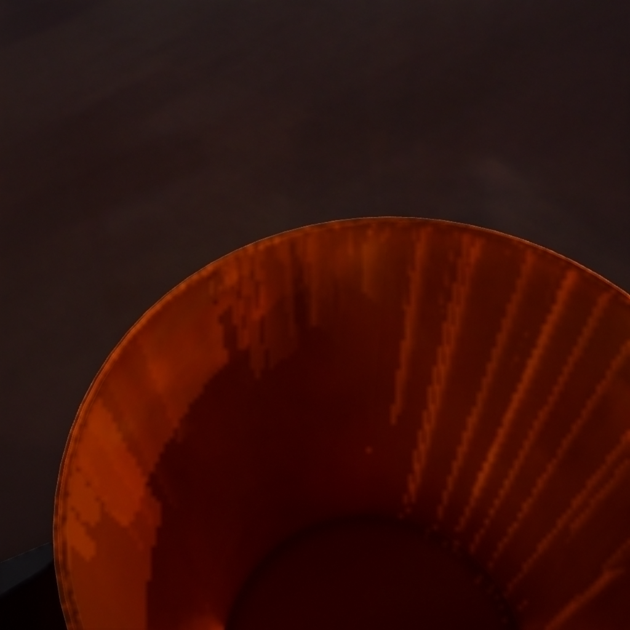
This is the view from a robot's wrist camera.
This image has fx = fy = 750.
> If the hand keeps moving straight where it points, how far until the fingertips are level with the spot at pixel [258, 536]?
The spot at pixel [258, 536] lies ahead of the gripper tips, along the gripper axis, by 4.4 centimeters.
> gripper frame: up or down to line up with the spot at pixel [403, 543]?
For pointing at the spot at pixel [403, 543], the required vertical shift in the gripper's own frame is down.
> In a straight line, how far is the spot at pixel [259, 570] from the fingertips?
The spot at pixel [259, 570] is located 5.9 centimeters from the end effector's fingertips.
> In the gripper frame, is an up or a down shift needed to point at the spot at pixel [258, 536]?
In the tool frame, pointing straight at the spot at pixel [258, 536] requires the gripper to move down.
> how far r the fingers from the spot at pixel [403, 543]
Measured at the fingertips, my distance to the spot at pixel [403, 543] is 5.8 centimeters.
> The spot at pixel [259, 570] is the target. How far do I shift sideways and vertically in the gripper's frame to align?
The sideways and vertical offset from the gripper's axis to the spot at pixel [259, 570] is 2.4 centimeters left and 2.4 centimeters down.
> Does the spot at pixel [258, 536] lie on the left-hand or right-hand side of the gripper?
To line up with the spot at pixel [258, 536], the gripper must shift left.
